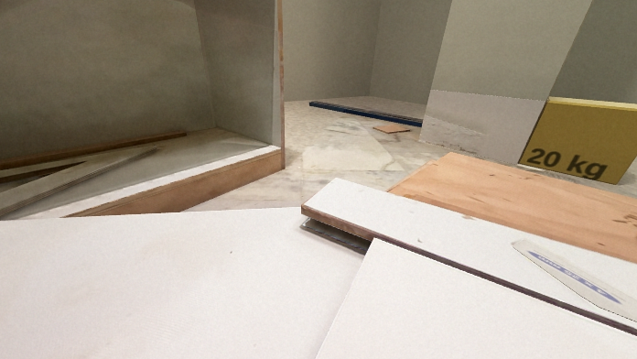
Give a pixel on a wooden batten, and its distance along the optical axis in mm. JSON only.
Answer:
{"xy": [43, 158], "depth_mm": 712}

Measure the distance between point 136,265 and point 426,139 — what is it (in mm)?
1454

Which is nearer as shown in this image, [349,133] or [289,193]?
[289,193]

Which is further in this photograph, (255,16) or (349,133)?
(349,133)

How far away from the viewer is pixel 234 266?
1.043 feet

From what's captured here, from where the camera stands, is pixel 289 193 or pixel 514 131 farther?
pixel 514 131

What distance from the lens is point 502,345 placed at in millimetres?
212

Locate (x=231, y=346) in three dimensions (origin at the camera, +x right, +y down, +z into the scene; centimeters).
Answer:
(-8.7, 16.6, 22.9)

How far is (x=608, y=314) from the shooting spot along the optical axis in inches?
9.15

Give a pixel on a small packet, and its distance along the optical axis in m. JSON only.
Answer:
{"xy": [610, 302], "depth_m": 0.242}

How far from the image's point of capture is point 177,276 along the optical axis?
299mm

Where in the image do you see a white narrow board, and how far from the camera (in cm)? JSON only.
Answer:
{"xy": [421, 224], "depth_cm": 34.9}

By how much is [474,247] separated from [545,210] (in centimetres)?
30.6

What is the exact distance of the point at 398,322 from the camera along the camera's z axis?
229 millimetres

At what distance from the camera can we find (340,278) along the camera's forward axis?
0.306 metres

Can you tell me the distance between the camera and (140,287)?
0.283 metres

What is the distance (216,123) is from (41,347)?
3.504 feet

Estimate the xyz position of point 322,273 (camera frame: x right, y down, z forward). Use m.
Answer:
(0.005, 0.127, 0.313)

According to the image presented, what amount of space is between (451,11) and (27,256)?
5.311ft

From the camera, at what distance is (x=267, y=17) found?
2.466ft
